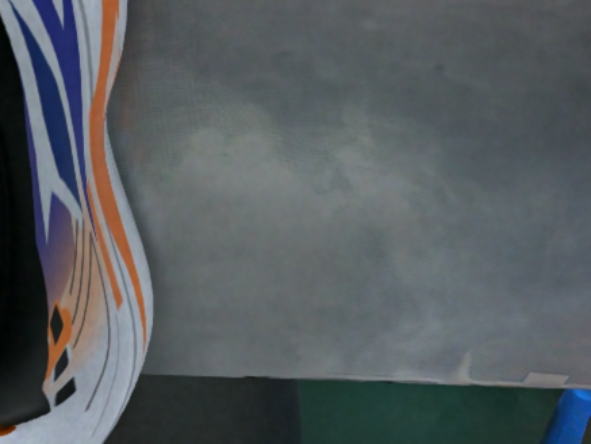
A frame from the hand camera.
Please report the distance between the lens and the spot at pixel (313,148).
roughly 320mm
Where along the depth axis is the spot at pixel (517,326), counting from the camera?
roughly 378mm
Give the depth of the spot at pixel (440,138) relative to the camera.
roughly 316mm
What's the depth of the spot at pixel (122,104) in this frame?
roughly 304mm
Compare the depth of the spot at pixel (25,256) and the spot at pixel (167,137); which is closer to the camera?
the spot at pixel (25,256)
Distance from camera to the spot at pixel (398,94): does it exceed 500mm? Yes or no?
no
